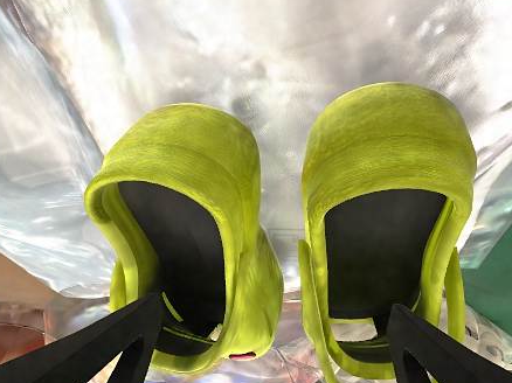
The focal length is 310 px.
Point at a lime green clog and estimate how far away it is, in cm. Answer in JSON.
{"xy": [359, 185], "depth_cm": 13.5}
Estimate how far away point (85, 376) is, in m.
0.074
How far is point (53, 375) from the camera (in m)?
0.064
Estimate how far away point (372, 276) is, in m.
0.274
